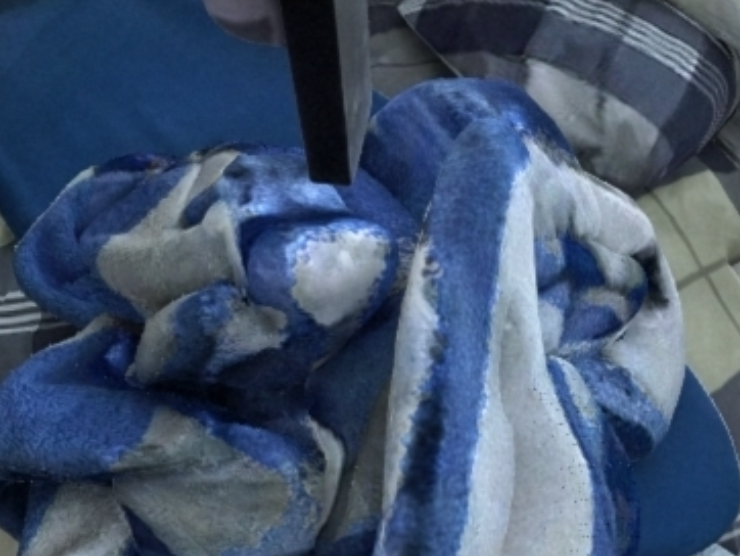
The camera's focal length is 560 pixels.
Operator: Judging by depth only, is the point at x=438, y=448 nearer to the viewer than the point at x=681, y=148?
Robot: yes
Operator: The point at x=154, y=319 and the point at x=41, y=424: distance in inches?
Robot: Around 2.5in.
Operator: Which is further off, the point at x=154, y=319 or the point at x=27, y=125?
Robot: The more distant is the point at x=27, y=125.
